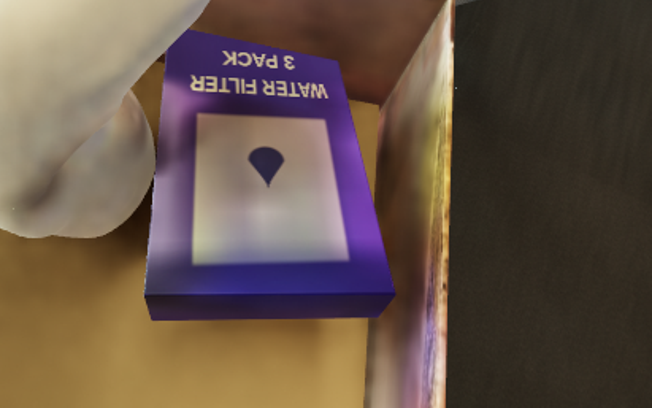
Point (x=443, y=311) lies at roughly 275 mm from the camera.
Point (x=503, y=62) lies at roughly 1591 mm from the camera.
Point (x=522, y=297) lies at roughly 1352 mm from the camera.
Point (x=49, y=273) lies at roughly 383 mm from the camera.
